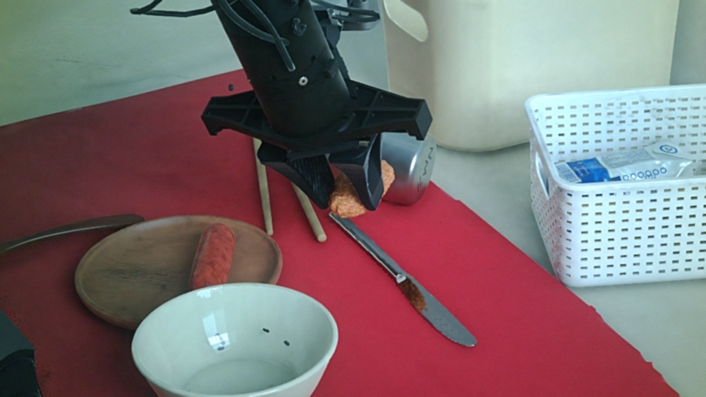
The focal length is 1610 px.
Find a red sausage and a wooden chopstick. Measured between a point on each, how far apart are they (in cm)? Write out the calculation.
Red sausage: pixel (211, 248), depth ≈ 113.6 cm
Wooden chopstick: pixel (320, 233), depth ≈ 121.1 cm
Difference in the image plane ≈ 7.6 cm
Depth difference = 121.1 − 113.6 = 7.5 cm
Total distance = √(difference in the image plane² + depth difference²) = √(7.6² + 7.5²) = 10.7 cm
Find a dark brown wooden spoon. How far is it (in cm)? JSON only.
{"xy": [12, 246], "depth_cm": 119.8}
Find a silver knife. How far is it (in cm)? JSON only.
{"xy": [443, 320], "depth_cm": 110.9}
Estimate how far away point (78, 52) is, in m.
1.55
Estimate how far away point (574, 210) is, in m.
1.12
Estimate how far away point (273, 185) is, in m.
1.30
